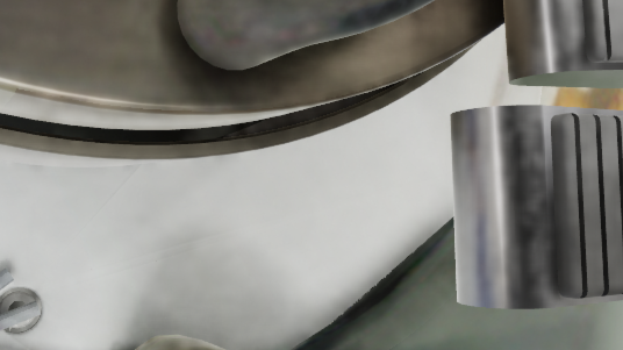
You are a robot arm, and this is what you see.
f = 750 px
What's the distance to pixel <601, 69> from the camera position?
3.9 inches
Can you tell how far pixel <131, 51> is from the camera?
3.4 inches
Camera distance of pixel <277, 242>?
7.3 inches
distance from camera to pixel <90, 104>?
3.3 inches
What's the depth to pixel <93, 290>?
6.5 inches
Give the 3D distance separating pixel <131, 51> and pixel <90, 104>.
0.3 inches
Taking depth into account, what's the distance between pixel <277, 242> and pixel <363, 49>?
3.6 inches
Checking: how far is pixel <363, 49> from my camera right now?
4.0 inches
